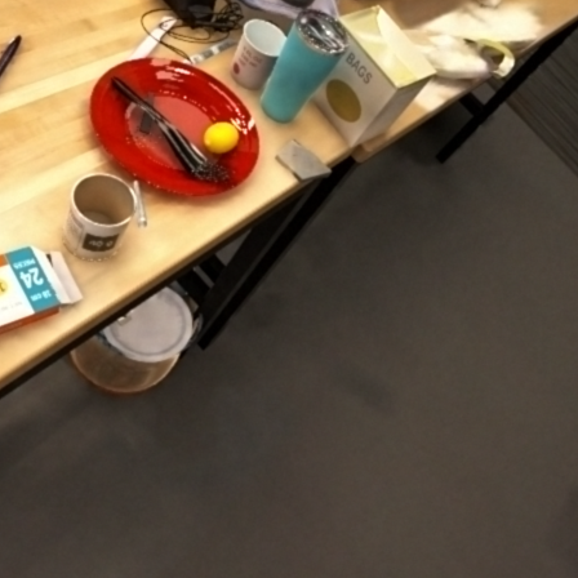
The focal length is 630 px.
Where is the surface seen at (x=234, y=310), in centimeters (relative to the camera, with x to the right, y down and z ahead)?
(-14.8, 5.8, 169.5)

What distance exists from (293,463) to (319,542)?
229mm

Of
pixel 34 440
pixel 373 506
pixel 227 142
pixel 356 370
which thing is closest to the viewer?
pixel 227 142

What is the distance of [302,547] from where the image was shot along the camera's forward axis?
1.780m

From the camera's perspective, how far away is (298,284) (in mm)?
2187

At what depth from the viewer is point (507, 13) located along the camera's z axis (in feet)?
5.279

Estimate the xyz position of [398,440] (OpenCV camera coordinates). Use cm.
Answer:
(36.0, 50.0, 206.7)

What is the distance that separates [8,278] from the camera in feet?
2.349

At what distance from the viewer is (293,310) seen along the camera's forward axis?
212.9 centimetres

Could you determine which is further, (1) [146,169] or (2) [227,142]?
(2) [227,142]

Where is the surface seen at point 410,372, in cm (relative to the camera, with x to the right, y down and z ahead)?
(43.2, 29.5, 221.6)

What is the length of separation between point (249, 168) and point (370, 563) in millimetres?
1361

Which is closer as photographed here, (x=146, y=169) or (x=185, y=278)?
(x=146, y=169)

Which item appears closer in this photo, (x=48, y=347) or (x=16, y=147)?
(x=48, y=347)

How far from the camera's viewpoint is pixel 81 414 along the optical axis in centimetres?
169.7

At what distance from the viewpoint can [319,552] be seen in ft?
5.883

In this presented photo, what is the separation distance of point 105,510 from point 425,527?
3.212ft

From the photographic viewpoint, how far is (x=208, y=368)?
190.7 centimetres

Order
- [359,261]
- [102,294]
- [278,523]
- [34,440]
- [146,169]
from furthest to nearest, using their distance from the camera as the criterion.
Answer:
[359,261]
[278,523]
[34,440]
[146,169]
[102,294]

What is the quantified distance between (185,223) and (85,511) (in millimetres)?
1034

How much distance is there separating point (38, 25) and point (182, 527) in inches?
49.95

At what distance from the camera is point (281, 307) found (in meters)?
2.115

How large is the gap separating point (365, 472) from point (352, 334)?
0.470 m
